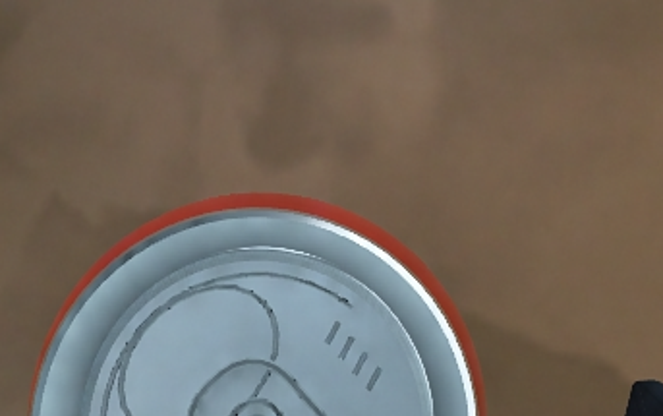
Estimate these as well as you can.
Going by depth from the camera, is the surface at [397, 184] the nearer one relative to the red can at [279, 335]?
No.
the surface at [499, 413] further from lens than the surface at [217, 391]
Yes.
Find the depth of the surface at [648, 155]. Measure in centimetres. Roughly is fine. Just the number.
25
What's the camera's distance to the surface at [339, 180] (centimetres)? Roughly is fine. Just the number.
24
